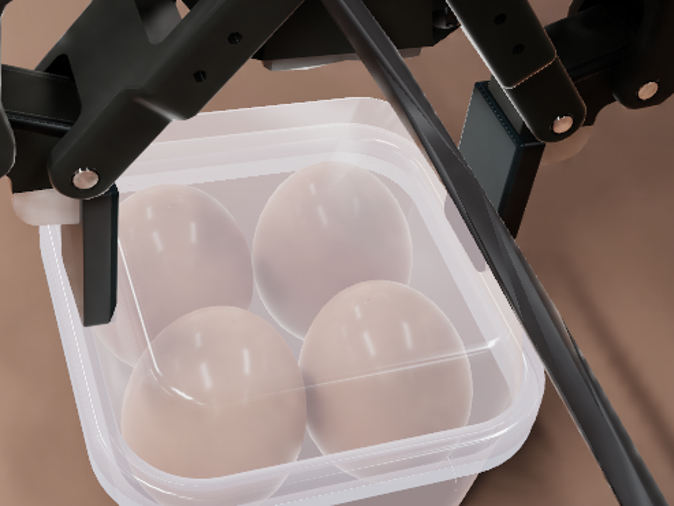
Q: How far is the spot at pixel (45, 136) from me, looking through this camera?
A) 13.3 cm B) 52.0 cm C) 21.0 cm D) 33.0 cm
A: C) 21.0 cm
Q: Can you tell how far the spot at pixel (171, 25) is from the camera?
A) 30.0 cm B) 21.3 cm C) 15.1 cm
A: B) 21.3 cm
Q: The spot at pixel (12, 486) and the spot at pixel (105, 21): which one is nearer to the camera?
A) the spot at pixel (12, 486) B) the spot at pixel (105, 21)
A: B) the spot at pixel (105, 21)
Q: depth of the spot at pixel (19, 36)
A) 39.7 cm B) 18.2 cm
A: A) 39.7 cm
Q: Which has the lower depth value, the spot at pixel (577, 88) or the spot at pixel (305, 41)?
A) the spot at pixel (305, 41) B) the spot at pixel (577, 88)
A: A) the spot at pixel (305, 41)
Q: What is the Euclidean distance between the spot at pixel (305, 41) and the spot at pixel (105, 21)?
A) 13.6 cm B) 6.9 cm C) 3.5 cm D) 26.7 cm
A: C) 3.5 cm
